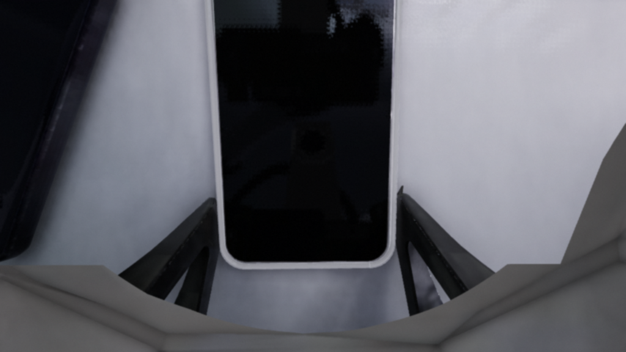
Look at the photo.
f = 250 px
> Depth to pixel x=389, y=155, please. In cm, please. Reply in plain English.
Pixel x=389, y=155 has a depth from the camera of 10.3 centimetres.
> Determine whether pixel x=49, y=182 is positioned at a distance of less than 5 centimetres from the camera. (yes/no)
no
> I'd like to know the distance between pixel x=389, y=155 and pixel x=265, y=43. In cm, please. Reply in plain English.
Taking depth into account, pixel x=389, y=155 and pixel x=265, y=43 are 6.6 centimetres apart.
> What is the Euclidean distance between pixel x=378, y=29 and pixel x=419, y=219 (cm)? Reply in plain English.
Pixel x=378, y=29 and pixel x=419, y=219 are 7.3 centimetres apart.
